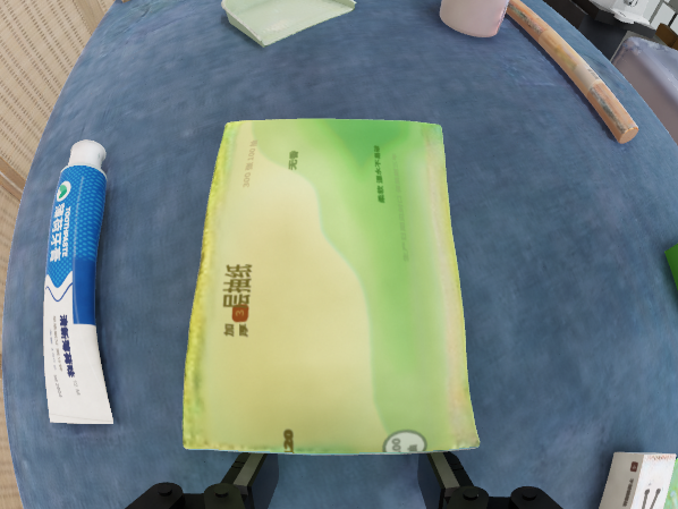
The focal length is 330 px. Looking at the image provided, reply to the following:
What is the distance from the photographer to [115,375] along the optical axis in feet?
0.53

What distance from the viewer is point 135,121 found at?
0.801 feet

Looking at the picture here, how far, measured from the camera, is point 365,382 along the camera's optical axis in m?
0.09

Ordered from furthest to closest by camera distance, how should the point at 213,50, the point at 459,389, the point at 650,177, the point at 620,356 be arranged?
1. the point at 213,50
2. the point at 650,177
3. the point at 620,356
4. the point at 459,389

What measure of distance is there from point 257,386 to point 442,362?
5.8 centimetres

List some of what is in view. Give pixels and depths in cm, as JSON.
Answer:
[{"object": "light green dustpan", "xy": [246, 7], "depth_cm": 31.0}, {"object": "jar", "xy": [489, 10], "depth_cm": 24.3}, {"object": "brown wooden rod", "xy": [517, 9], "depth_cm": 28.2}]

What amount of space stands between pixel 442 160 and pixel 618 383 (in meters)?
0.18

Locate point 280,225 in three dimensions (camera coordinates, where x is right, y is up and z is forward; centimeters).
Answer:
(-2.0, 1.0, 11.3)

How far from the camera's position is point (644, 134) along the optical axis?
23.0 cm

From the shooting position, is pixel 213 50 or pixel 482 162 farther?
pixel 213 50

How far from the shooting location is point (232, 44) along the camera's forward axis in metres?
0.28

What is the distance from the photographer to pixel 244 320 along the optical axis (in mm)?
100

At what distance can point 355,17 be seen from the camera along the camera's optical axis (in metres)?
0.29

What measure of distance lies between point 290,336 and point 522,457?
14.8 centimetres

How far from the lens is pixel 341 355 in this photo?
9.7 cm

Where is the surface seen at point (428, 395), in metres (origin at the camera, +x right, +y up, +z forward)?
(0.027, -0.043, 0.094)

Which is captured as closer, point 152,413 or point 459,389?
point 459,389

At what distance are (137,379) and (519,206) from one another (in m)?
0.26
